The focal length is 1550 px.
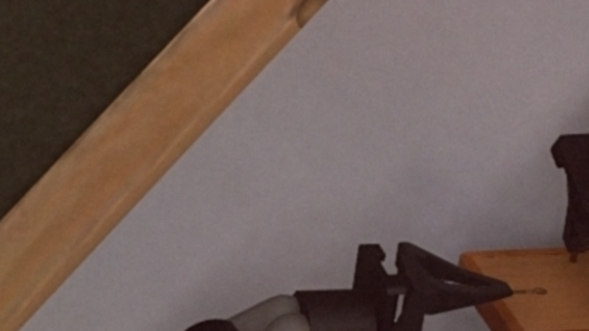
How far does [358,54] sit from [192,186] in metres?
0.178

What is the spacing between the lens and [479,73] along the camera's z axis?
4.177ft

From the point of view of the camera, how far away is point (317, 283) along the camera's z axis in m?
1.230

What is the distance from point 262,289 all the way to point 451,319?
15.2cm

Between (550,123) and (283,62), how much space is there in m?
0.228

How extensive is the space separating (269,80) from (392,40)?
0.356 ft

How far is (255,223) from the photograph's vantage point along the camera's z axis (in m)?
1.257

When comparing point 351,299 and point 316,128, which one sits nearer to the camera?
point 351,299

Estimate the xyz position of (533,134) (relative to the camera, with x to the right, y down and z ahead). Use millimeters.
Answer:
(192, -25, 1247)

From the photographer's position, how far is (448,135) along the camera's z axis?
1.258 meters

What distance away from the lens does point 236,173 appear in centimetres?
127.5

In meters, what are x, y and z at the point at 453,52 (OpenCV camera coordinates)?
(0.132, -0.094, 1.284)

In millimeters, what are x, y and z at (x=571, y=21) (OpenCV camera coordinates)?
(229, -119, 1277)

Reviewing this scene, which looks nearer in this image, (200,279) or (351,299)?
(351,299)

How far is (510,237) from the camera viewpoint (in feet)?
4.002

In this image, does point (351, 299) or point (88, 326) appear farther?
point (88, 326)

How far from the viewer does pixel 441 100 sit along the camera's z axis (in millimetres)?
1270

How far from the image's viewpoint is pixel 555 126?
1.247m

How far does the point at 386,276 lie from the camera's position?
100.4 cm

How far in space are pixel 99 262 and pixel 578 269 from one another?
39.0cm

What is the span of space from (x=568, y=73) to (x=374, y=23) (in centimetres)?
16.8
